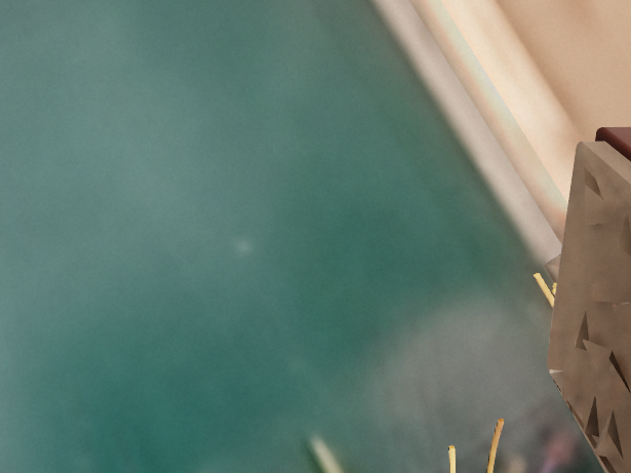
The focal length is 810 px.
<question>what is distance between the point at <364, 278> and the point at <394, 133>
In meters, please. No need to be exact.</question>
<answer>Approximately 0.05 m.</answer>
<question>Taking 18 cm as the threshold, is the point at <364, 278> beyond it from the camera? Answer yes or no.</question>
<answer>yes</answer>
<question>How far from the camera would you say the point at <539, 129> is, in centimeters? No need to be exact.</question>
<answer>The camera is 24 cm from the point at <539, 129>.</answer>
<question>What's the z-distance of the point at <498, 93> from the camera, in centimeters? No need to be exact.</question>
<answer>Its depth is about 24 cm.</answer>
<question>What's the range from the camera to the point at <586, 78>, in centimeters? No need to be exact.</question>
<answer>It's roughly 26 cm from the lens.</answer>
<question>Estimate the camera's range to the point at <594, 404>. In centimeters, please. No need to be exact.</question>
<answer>I'd say 6 cm.</answer>
